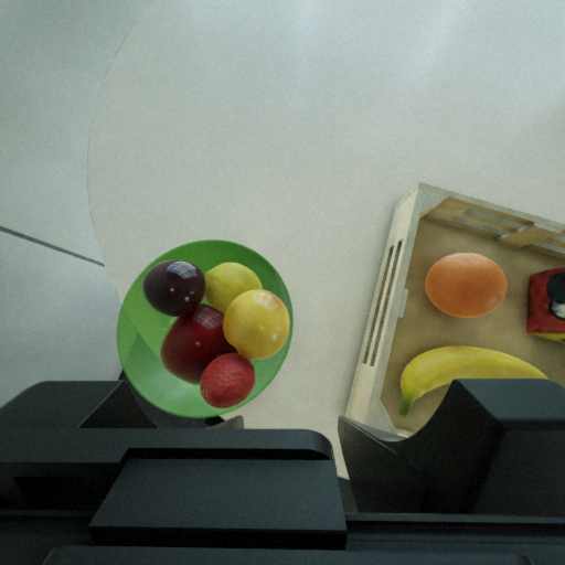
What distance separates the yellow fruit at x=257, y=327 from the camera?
19.0 cm
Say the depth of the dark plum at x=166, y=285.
19.4 cm
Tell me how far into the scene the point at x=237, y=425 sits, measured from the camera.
12.8 cm
